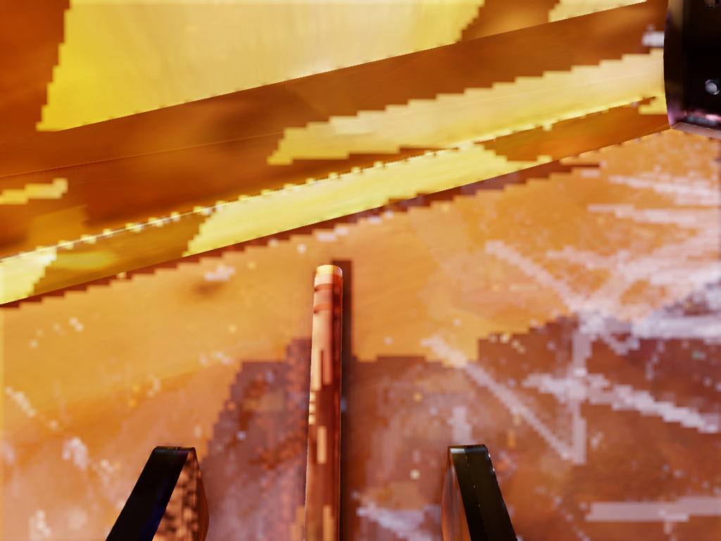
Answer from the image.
<question>Horizontal alignment with the surface at (x=612, y=463) requires moving which way, left or right? Reply in plain English.</question>
<answer>Confirmed: right.</answer>
<question>What distance separates the crayon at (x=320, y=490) from the camera? Reply in plain English.</question>
<answer>It's about 104 mm away.</answer>
<question>Is the surface at (x=411, y=381) less than 20 mm from where the fingers end? Write 1 for yes and 0 for no.</question>
<answer>0</answer>
<question>Project the fingertip-to-surface at (x=87, y=286) vector onto the approach axis: how long is it? Reply in plain English.</question>
<answer>I'd say 57 mm.</answer>
<question>How far does the TCP still need to travel forward to reach the level of the surface at (x=612, y=463)? Reply in plain English.</question>
<answer>About 20 mm, forward only.</answer>
<question>Need the left-right offset of the crayon wrt the fingertips. Reply in plain English.</question>
<answer>2 mm left, approximately.</answer>
<question>Looking at the image, is the surface at (x=87, y=286) situated on the gripper's left or right? Reply in plain English.</question>
<answer>From what I can see, left.</answer>
